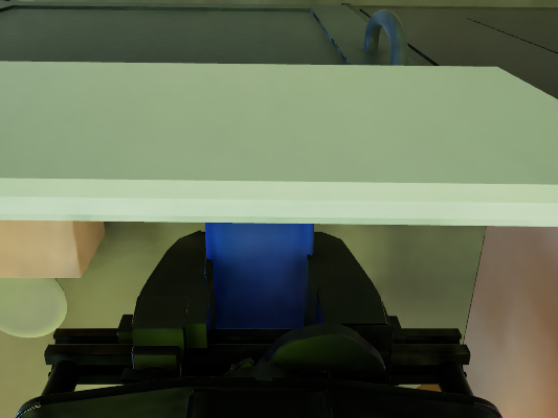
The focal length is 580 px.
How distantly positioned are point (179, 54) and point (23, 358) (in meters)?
0.179

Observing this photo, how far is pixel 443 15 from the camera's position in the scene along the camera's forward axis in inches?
20.08

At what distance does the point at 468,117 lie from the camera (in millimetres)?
137

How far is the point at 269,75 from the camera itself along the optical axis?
0.573ft

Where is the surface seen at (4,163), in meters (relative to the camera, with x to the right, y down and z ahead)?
(-0.050, -0.008, 0.103)

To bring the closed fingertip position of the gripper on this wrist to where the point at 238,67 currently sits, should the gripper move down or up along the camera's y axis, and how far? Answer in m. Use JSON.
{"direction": "up", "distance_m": 0.063}

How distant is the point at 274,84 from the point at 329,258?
0.052 metres

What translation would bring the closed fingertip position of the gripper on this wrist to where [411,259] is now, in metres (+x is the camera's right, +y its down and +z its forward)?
(0.054, 0.000, 0.029)

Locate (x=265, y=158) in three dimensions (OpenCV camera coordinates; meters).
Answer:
(-0.003, -0.010, 0.109)

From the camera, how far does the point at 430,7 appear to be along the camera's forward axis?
22.98 inches

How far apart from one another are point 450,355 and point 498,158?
50 millimetres

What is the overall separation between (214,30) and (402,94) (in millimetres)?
277

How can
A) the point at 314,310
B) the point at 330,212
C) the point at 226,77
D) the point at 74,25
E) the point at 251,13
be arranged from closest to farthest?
the point at 330,212 < the point at 314,310 < the point at 226,77 < the point at 74,25 < the point at 251,13

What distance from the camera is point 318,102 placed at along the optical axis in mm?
147

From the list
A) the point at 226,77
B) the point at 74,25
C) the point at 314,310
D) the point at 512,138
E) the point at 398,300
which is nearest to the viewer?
the point at 512,138

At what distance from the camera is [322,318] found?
0.441 ft

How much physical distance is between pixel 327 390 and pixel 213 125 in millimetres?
61

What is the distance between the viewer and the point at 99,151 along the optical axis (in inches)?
4.35

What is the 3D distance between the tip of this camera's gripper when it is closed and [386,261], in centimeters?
5.4

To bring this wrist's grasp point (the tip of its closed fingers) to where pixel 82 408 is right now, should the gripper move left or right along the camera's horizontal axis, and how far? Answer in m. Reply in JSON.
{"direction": "left", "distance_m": 0.034}

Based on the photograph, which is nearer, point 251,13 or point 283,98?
point 283,98

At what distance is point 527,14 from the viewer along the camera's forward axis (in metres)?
0.527

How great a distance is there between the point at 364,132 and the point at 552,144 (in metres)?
0.038

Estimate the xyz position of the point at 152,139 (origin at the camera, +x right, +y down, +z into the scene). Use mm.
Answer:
(-26, -14, 117)

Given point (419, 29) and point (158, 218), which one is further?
point (419, 29)

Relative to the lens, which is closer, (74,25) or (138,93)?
(138,93)

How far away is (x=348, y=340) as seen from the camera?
0.123 meters
